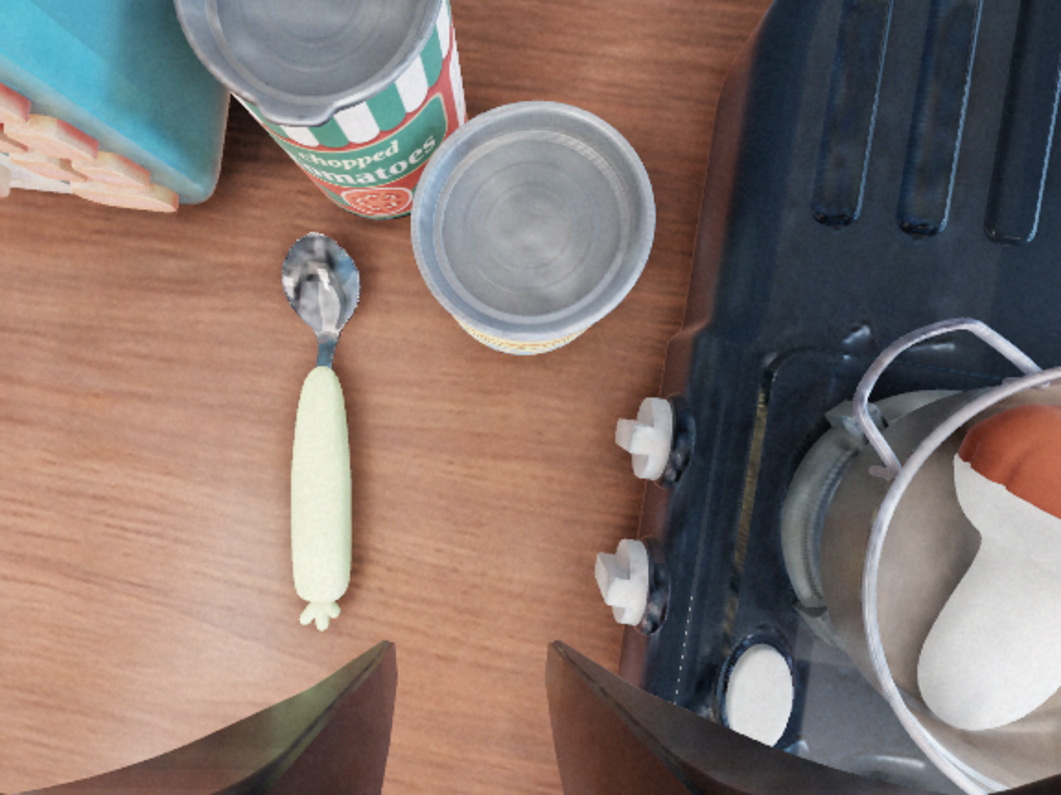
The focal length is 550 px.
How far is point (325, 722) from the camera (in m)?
0.064
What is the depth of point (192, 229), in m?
0.219
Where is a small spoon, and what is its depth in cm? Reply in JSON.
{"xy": [326, 538], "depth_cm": 20.0}
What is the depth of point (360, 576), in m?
0.215
